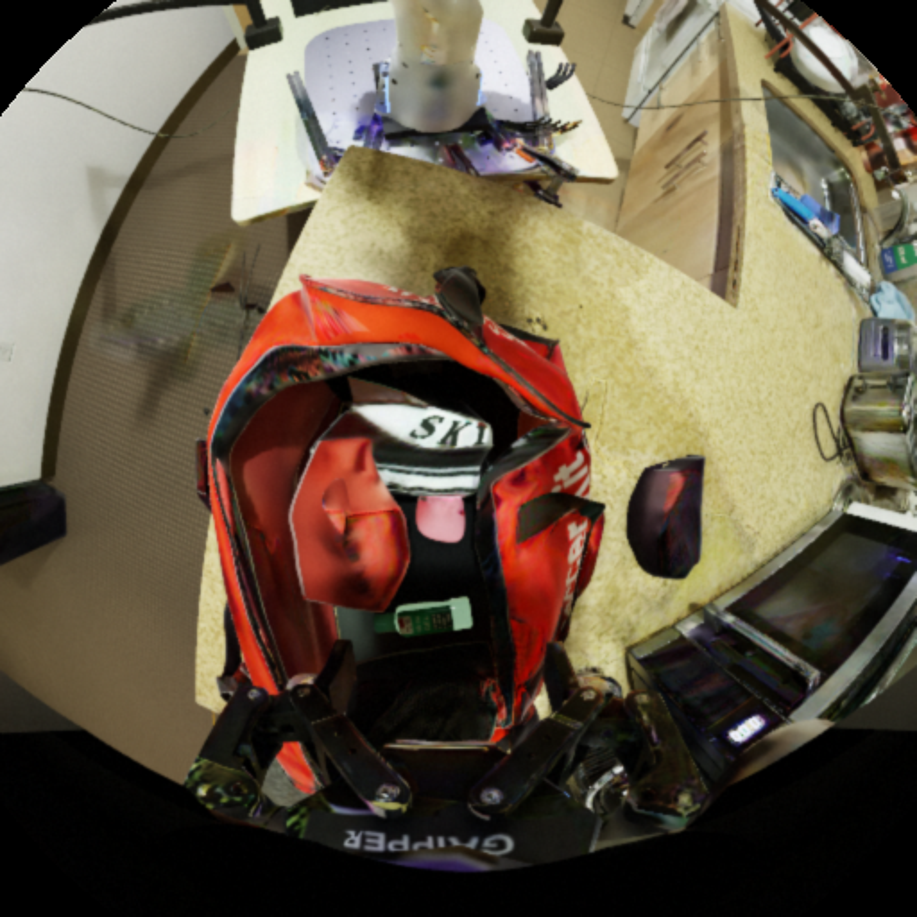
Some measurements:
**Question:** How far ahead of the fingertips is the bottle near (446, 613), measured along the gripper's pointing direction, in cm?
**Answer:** approximately 24.5 centimeters

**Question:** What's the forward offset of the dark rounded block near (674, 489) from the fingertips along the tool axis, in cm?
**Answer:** approximately 24.7 centimeters

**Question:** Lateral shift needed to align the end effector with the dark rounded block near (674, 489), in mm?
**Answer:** 259 millimeters to the right

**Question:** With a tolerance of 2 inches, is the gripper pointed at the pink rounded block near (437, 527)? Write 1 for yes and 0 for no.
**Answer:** 1

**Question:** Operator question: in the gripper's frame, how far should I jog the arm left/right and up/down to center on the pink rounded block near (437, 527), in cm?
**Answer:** 1.4 centimeters to the left, 1.3 centimeters up

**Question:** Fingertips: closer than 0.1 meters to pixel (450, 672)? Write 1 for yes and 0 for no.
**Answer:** 0

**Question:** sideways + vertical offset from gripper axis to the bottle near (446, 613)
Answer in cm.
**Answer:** 0.9 centimeters to the left, 11.1 centimeters down

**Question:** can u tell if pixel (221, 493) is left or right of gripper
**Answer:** left

